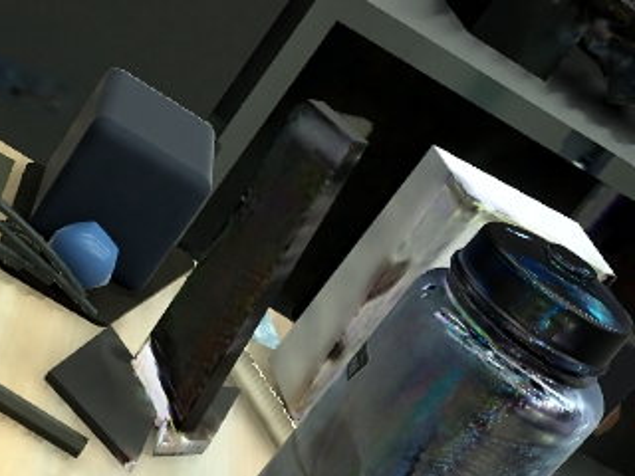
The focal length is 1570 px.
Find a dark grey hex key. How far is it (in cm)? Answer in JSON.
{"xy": [46, 423], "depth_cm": 71.1}
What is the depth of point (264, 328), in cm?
95.5
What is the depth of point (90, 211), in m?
0.851
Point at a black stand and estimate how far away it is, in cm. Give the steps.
Pixel: (163, 393)
Opposite edges: (99, 439), (347, 180)
Size in the image = √((347 - 99)² + (439 - 180)²) = 359 px
Real size ≈ 16.7 cm
Distance = focal length × real size / size in the image = 1570 × 16.7 / 359 = 73.0 cm
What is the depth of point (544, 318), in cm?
57.0
